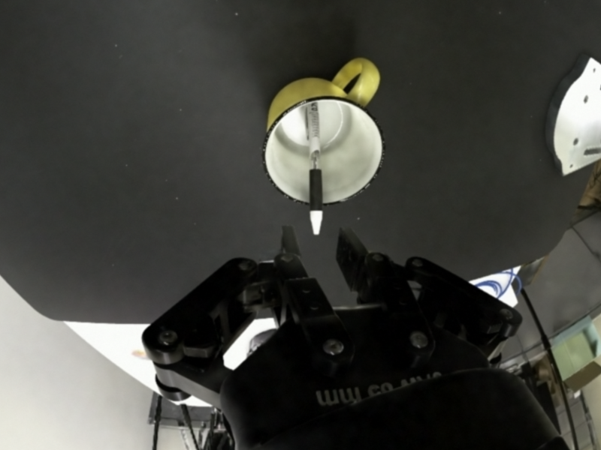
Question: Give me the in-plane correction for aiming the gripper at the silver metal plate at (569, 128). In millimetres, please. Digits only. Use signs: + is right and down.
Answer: 400, -108

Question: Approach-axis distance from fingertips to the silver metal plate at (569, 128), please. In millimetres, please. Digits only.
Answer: 105

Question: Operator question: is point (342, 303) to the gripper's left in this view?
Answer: no

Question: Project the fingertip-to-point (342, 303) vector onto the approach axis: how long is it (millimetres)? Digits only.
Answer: 256

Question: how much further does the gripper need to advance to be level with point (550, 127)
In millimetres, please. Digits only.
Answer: 117

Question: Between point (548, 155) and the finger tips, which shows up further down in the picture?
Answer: the finger tips

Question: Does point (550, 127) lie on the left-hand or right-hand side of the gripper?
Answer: right

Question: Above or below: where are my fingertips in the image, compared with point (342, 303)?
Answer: above

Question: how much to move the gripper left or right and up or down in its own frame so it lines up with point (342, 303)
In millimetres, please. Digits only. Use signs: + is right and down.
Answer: 114, 247

